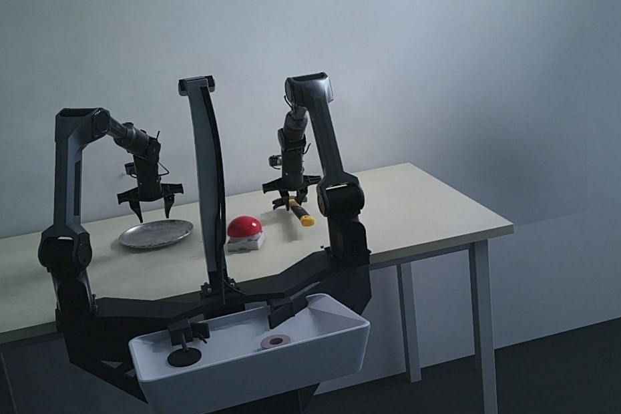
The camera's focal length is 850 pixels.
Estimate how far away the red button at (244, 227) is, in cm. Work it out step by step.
Actual size ≈ 8.7 cm
Opposite edges: (243, 215), (246, 249)
Size in pixels = sqrt((246 - 243)^2 + (249 - 215)^2) = 34 px
Depth = focal length * actual size / size in pixels = 850 * 8.7 / 34 = 217.5 cm
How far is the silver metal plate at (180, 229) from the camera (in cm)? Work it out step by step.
Actual size ≈ 20.3 cm
Opposite edges: (118, 240), (194, 227)
Size in pixels = sqrt((194 - 118)^2 + (240 - 227)^2) = 77 px
Depth = focal length * actual size / size in pixels = 850 * 20.3 / 77 = 224.1 cm
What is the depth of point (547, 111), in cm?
285.7
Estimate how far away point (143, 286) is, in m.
1.975
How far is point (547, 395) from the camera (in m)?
2.730
